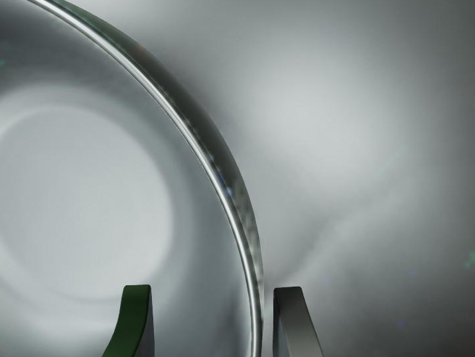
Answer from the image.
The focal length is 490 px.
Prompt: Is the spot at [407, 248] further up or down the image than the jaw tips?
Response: In the image, the spot at [407, 248] appears further up.

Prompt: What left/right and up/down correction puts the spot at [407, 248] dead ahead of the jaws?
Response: Approximately 7 centimeters right and 0 centimeters up.

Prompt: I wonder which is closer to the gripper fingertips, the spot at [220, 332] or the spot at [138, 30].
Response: The spot at [220, 332] is the closer one.

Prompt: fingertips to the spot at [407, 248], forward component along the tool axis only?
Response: Around 4 centimeters forward.

